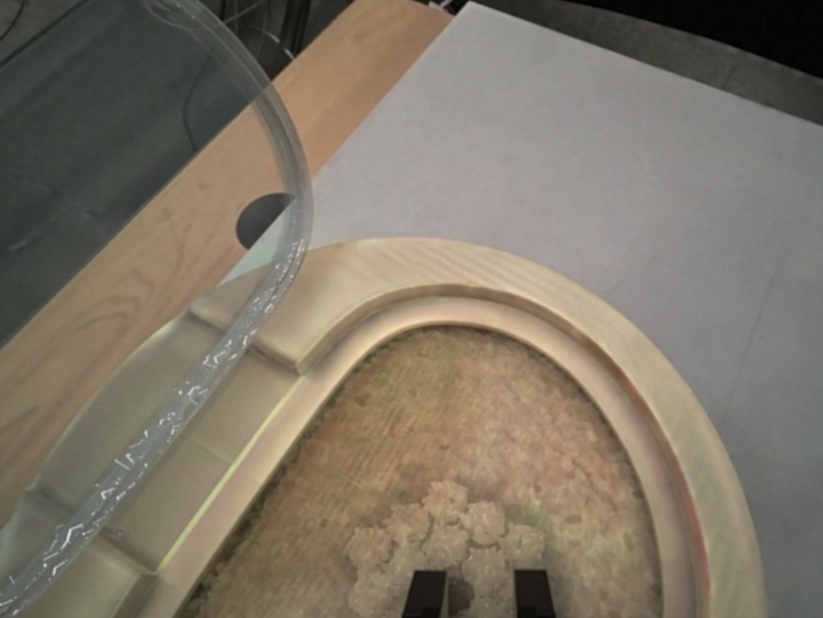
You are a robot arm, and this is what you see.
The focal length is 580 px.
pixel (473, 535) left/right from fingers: 0.2cm to the left.
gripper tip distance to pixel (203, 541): 7.4cm.
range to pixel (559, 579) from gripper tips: 2.4cm.
